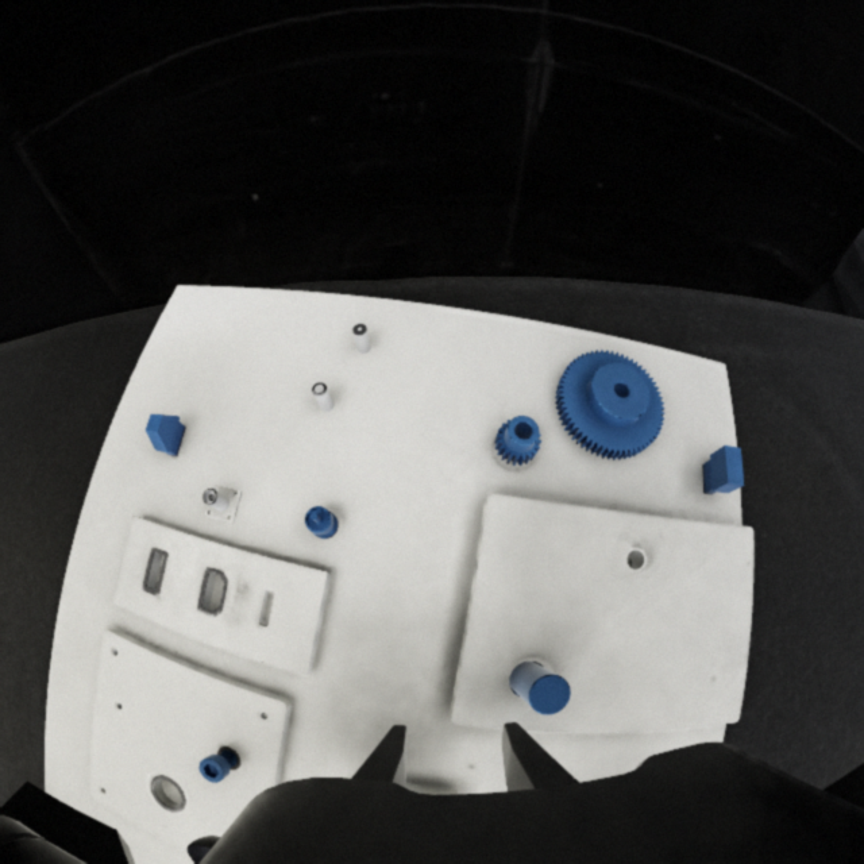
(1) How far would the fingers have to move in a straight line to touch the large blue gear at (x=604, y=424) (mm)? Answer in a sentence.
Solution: The fingertips are 163 millimetres from the large blue gear at (x=604, y=424).
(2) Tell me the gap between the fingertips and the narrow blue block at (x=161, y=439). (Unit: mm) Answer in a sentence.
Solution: I estimate 194 millimetres.
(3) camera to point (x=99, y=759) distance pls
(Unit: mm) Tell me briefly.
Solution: Around 138 millimetres.
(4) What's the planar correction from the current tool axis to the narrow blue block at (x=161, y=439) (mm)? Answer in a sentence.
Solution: To center the narrow blue block at (x=161, y=439) on the tool axis, the gripper moves 149 millimetres left and 85 millimetres up.
